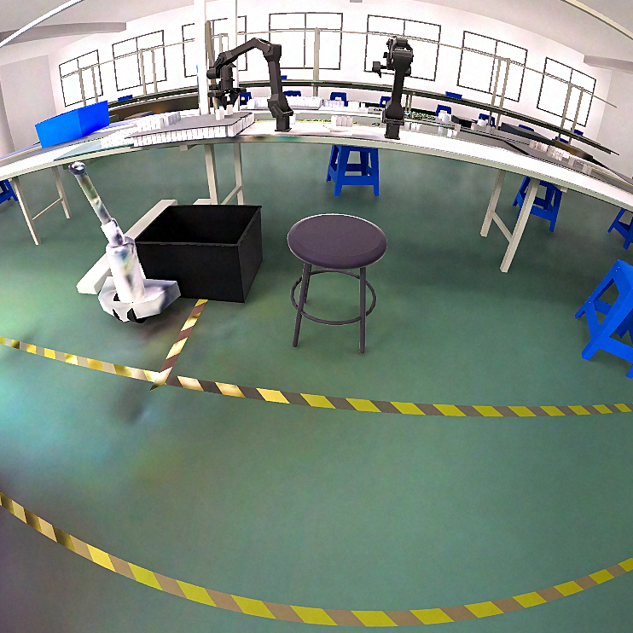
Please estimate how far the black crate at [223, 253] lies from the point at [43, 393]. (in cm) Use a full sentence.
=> A straight line from the black crate at [223, 253] to the point at [43, 393] would be 106.2cm long.
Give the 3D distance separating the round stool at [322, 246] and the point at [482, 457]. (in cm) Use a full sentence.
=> The distance from the round stool at [322, 246] to the point at [482, 457] is 93.1cm.
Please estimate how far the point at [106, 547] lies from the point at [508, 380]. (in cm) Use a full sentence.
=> A string stretched from the point at [106, 547] to the point at [508, 380] would measure 165.2cm.
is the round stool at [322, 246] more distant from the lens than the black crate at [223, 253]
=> No
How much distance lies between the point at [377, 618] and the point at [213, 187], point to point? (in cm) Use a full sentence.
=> Measured in 3D, the distance from the point at [377, 618] to the point at [213, 187] is 203.3cm.
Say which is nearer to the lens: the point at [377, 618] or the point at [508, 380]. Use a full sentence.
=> Of the point at [377, 618] and the point at [508, 380], nearest the camera position is the point at [377, 618].
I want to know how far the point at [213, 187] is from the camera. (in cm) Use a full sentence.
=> The point at [213, 187] has a depth from the camera of 171.2cm.
